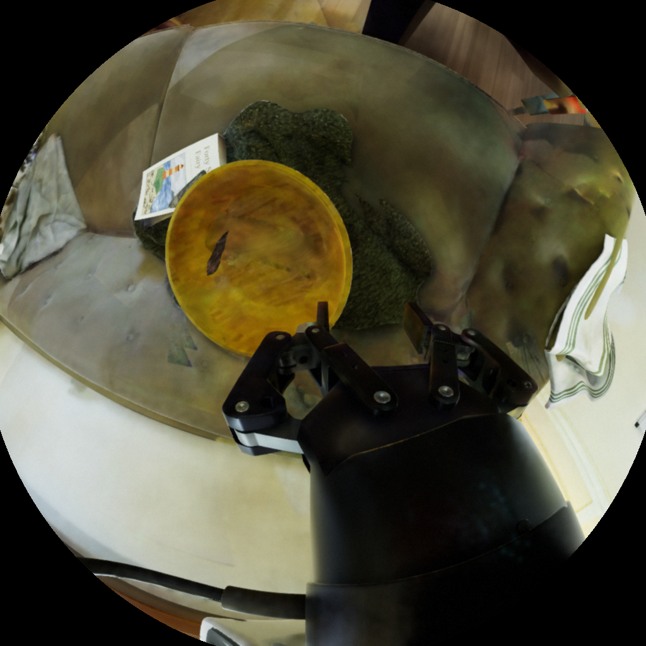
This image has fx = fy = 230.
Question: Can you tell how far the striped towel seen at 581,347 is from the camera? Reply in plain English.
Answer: The striped towel seen at 581,347 has a depth from the camera of 21.4 cm.

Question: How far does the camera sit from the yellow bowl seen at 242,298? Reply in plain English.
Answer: The camera sees the yellow bowl seen at 242,298 at a depth of 41.0 cm.

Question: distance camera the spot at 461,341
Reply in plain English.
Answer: The spot at 461,341 has a depth from the camera of 12.1 cm.

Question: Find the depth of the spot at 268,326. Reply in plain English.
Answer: The spot at 268,326 has a depth from the camera of 39.4 cm.

